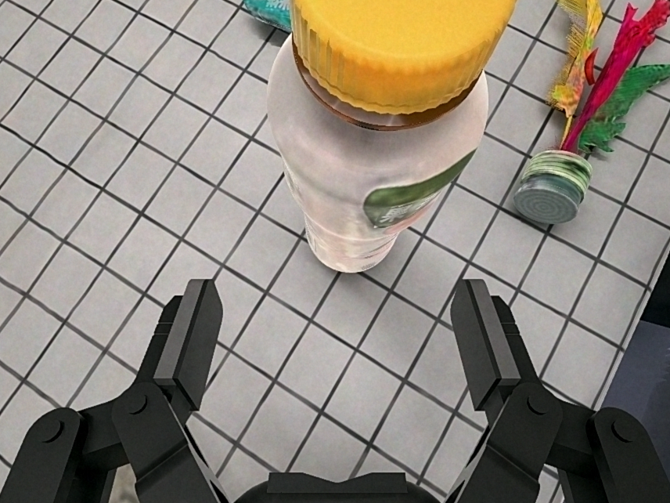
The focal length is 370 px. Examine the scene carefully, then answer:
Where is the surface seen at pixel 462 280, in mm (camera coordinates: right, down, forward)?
(43, 10, 126)

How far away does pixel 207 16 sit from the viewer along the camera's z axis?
0.318m

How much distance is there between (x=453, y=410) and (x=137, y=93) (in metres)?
0.343

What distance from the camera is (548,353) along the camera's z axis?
0.253 m

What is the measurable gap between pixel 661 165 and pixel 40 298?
0.471m

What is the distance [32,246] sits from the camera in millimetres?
284

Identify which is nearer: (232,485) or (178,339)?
(178,339)

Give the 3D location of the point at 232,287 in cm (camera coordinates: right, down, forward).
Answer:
(-7.5, 2.7, 27.1)

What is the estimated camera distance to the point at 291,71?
9.1 cm

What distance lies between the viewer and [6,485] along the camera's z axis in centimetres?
8.1

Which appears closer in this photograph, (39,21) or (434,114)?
(434,114)

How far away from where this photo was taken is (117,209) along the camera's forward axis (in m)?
0.287

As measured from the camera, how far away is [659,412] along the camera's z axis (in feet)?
1.232

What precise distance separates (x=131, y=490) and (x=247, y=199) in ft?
0.690

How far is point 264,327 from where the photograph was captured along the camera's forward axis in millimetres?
265

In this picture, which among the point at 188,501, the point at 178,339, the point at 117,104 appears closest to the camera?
the point at 188,501

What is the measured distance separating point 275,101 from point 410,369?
210mm
